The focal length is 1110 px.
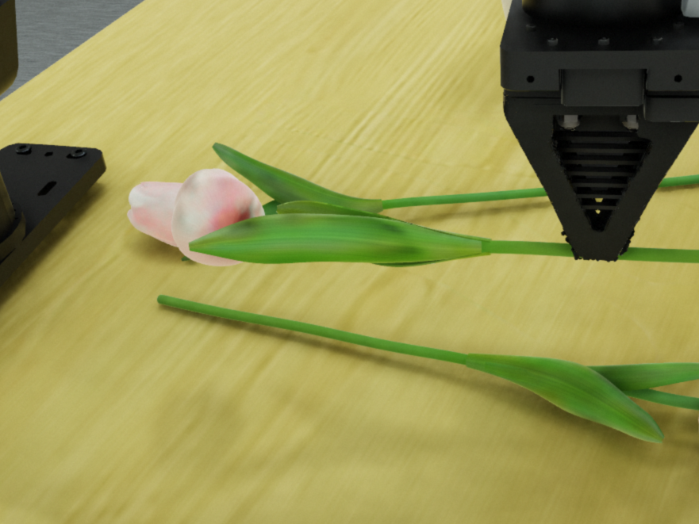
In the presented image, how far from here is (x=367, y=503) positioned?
447 millimetres

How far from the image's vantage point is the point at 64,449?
0.49m

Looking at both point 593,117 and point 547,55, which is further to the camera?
point 593,117

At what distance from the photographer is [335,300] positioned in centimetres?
55.5

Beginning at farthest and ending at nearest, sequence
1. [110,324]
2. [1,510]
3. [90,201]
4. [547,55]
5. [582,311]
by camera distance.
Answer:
[90,201] > [110,324] > [582,311] > [1,510] > [547,55]

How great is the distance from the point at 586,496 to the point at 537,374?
5.7 centimetres

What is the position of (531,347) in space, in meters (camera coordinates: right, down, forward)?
(0.083, 0.039, 0.509)

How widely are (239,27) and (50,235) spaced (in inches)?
10.66

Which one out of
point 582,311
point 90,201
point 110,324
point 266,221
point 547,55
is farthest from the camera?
point 90,201

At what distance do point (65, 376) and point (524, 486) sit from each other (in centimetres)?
22.8

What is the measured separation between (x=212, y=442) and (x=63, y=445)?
68 mm

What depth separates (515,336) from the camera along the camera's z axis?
51.6 cm

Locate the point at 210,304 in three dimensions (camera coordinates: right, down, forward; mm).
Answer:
(-70, 22, 566)

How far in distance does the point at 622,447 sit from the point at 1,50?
1.111 ft

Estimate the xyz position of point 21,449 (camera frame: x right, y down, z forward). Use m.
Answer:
(-0.145, 0.083, 0.499)

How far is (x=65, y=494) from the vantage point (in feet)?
1.55

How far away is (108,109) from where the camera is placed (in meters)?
0.75

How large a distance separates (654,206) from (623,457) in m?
0.18

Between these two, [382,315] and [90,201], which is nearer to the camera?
[382,315]

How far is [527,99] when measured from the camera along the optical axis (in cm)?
37.8

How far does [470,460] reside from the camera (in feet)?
1.50

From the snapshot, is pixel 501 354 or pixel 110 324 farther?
pixel 110 324

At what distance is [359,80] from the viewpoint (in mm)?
743
